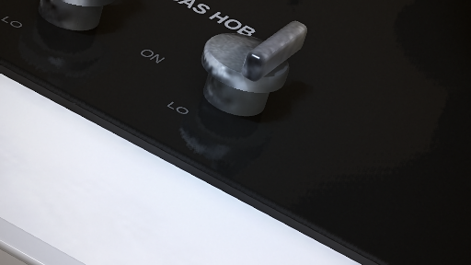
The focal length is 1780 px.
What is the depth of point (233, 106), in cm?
77.2
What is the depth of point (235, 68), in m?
0.760
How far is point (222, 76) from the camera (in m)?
0.762
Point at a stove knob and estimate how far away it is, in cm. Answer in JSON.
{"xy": [246, 66], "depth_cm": 75.4}
